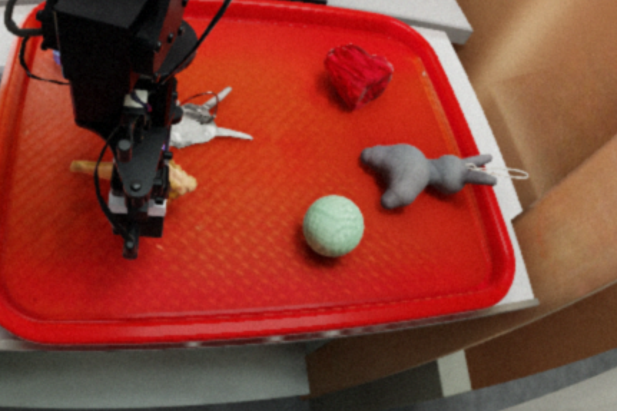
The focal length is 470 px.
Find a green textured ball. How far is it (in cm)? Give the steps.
Pixel: (331, 237)
Endpoints: (333, 194), (333, 256)
Apparent span = 256 − 194 = 62 px
Physical span ≈ 4.0 cm
Depth = focal length × physical span ÷ apparent span = 470 × 4.0 ÷ 62 = 30.3 cm
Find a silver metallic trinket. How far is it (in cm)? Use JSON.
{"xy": [201, 118], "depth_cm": 35.6}
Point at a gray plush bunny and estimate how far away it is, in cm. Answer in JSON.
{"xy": [398, 162], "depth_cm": 34.1}
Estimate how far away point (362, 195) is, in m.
0.356
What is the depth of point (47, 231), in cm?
29.4
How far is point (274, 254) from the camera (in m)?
0.318
